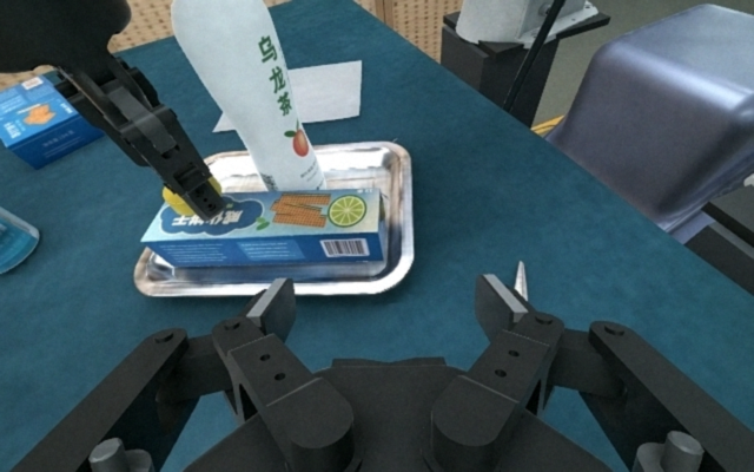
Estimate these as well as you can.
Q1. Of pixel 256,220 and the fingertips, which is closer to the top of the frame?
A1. pixel 256,220

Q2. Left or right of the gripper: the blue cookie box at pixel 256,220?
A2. left

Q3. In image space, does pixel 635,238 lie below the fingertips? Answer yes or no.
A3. no

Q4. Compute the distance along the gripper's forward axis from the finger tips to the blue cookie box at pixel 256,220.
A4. approx. 121 mm

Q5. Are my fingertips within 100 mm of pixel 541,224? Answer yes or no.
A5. no

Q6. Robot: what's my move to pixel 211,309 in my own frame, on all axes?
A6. left by 152 mm / down by 72 mm / forward by 109 mm

